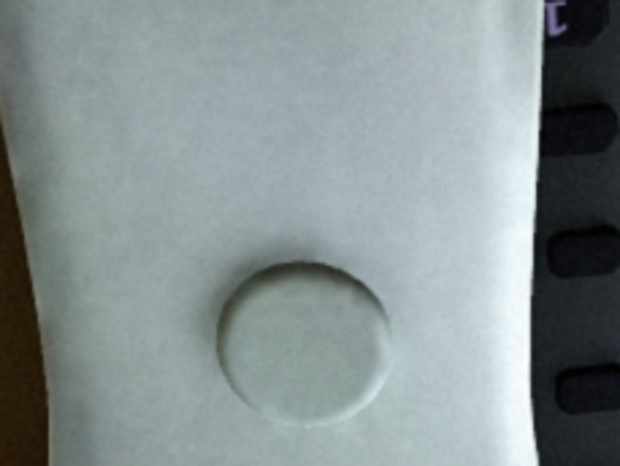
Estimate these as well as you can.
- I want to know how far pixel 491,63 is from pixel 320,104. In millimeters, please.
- 14 mm
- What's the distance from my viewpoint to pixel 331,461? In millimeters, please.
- It's about 168 mm away.
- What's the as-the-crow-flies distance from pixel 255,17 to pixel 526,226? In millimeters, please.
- I get 28 mm.
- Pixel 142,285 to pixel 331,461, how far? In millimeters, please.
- Roughly 21 mm.
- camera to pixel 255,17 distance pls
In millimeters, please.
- The camera is 157 mm from pixel 255,17.
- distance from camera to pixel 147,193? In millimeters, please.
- I'd estimate 162 mm.
